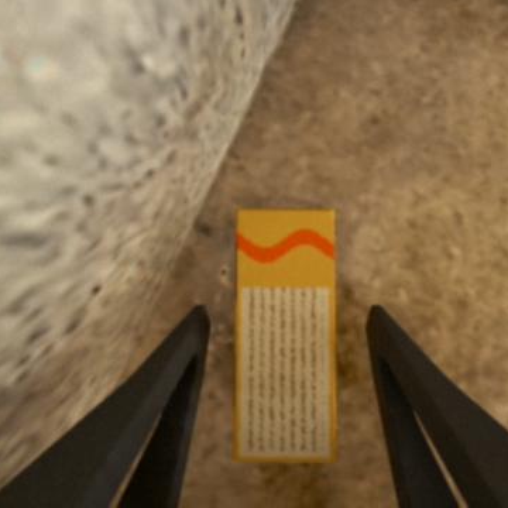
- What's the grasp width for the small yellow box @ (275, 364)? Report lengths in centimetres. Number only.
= 3.1
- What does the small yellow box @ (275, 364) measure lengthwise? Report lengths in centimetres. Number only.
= 7.7
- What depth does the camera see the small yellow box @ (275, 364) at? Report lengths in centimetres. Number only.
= 8.3
